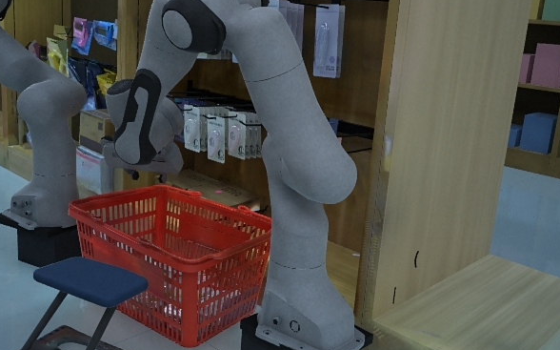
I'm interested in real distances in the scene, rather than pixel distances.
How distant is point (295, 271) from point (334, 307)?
10.0cm

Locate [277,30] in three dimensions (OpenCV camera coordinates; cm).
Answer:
(-0.4, -24.0, 97.3)

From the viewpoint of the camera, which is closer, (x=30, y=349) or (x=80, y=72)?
(x=30, y=349)

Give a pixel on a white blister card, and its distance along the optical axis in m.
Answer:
(190, 141), 1.747 m

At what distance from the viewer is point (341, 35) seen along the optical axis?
1484 millimetres

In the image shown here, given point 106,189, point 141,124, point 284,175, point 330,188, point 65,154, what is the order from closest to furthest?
point 330,188 → point 284,175 → point 141,124 → point 65,154 → point 106,189

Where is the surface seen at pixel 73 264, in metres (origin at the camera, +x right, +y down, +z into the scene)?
(-0.416, 0.180, 1.200)

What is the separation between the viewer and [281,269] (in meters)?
1.130

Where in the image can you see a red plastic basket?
(209, 234)

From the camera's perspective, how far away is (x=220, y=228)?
5.056ft

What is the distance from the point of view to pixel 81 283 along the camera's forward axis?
1126 mm

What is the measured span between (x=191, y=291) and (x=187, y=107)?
672 millimetres

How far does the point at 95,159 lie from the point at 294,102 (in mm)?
1092

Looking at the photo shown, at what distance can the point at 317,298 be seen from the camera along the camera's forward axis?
111.6 centimetres

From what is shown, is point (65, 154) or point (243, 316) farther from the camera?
point (65, 154)

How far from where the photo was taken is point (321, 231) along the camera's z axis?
3.671 ft

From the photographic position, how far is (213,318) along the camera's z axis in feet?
4.333

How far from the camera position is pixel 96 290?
1107 millimetres

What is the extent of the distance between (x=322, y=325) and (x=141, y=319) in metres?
0.481
